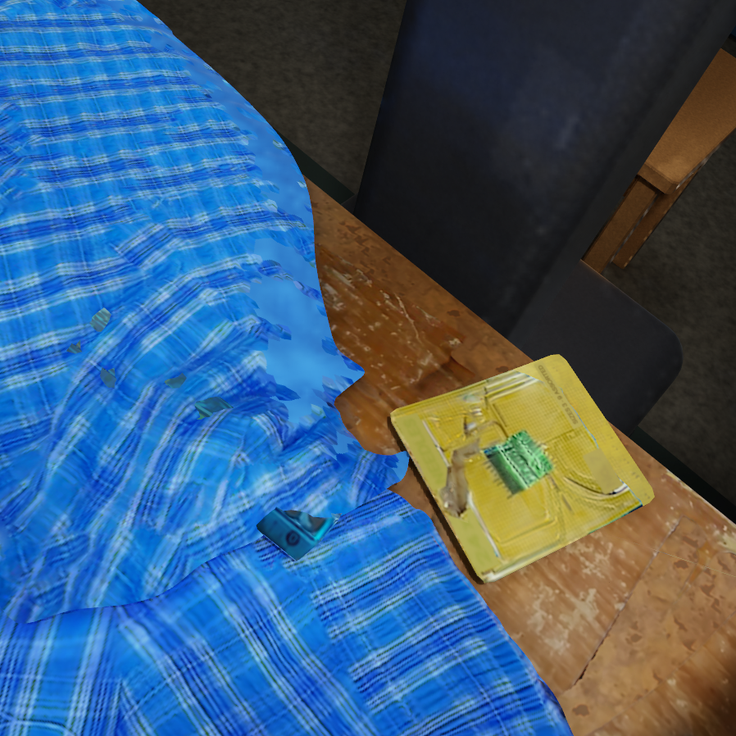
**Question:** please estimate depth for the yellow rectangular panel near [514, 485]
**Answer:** Around 0.401 m.

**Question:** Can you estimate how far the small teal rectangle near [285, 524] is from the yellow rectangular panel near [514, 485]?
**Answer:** Around 0.125 m.

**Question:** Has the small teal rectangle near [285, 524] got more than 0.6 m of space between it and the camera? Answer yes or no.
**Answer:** No.

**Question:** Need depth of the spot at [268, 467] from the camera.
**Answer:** Around 0.355 m.

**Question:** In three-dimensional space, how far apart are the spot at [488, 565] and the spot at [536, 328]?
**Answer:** Around 0.615 m.

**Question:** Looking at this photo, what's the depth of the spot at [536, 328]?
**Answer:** Around 0.948 m.

